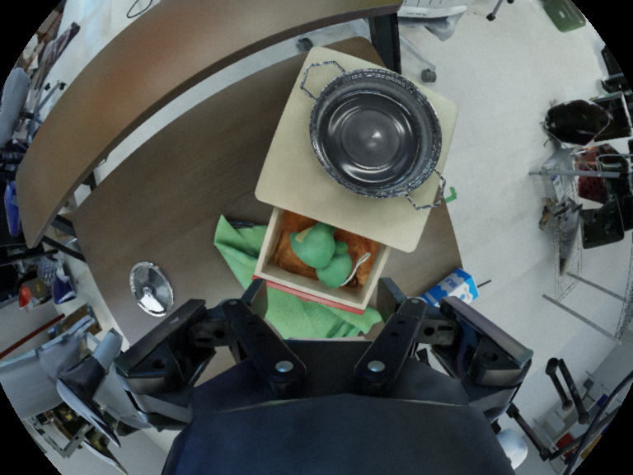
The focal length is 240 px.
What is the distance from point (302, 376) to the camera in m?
0.06

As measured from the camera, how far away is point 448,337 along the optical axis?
0.319 ft

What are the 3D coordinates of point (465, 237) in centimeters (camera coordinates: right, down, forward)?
(74.1, 0.2, 103.8)

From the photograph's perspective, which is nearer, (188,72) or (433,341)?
(433,341)

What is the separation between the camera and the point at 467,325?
81 millimetres

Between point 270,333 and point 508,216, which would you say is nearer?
point 270,333

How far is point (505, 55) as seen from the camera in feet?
2.67

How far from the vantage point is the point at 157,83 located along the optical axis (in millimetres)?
155

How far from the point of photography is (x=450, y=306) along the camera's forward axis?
96mm

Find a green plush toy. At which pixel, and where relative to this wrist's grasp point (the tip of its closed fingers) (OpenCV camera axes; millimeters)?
(337, 270), offset (15, -5, 56)

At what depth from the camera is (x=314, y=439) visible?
0.067 feet

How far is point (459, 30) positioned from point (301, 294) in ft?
5.11

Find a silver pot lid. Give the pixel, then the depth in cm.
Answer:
(151, 284), 32.2 cm

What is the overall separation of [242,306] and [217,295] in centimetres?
25.8

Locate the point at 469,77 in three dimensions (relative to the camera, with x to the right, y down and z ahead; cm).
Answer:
(79.0, -82.4, 86.7)

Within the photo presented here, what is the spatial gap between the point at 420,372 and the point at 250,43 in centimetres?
24.0

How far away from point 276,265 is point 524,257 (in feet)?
5.05

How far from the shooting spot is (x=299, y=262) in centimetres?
23.8

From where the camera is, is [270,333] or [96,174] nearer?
[270,333]
